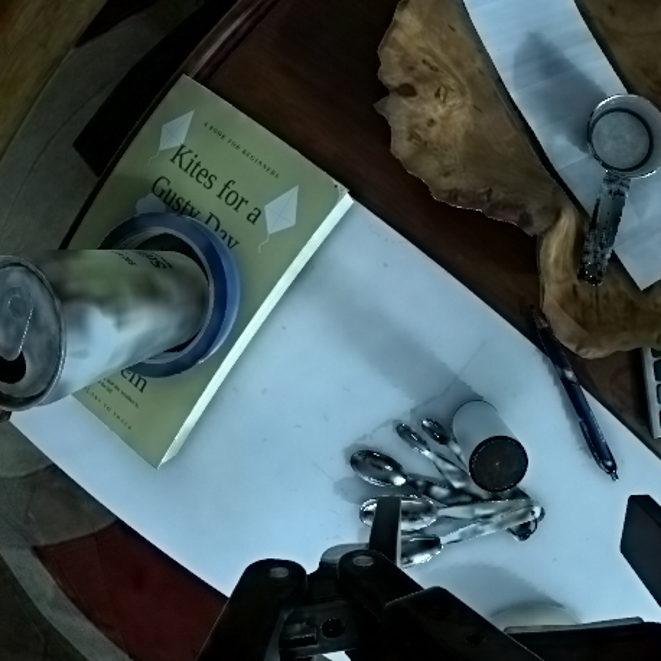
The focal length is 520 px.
The brown irregular bowl at x=485, y=132 lies at roughly 11.3 inches from the camera.
The distance from the camera to the white paper strip at x=556, y=59 is 11.2 inches.
The distance between the lens and the silver measuring spoons at x=419, y=517 is 13.1 inches.
In camera coordinates, pixel x=533, y=391 has a depth of 12.7 inches.
